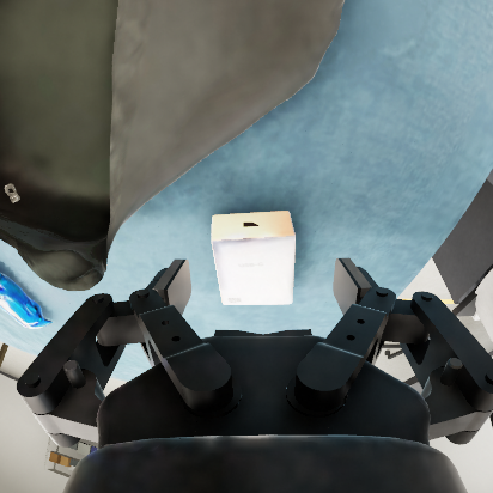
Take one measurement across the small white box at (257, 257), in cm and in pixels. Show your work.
Physical span ≈ 5.2 cm
Edges: (214, 257), (294, 257)
Span in the image = 294 - 214 = 80 px
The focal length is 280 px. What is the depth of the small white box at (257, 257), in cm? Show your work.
Distance = focal length * physical span / span in the image = 280 * 5.2 / 80 = 18.2 cm
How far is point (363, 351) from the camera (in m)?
0.065
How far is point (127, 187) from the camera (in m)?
0.140
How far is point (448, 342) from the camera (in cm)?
6.9
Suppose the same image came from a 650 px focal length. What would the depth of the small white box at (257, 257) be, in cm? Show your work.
Distance = focal length * physical span / span in the image = 650 * 5.2 / 80 = 42.2 cm
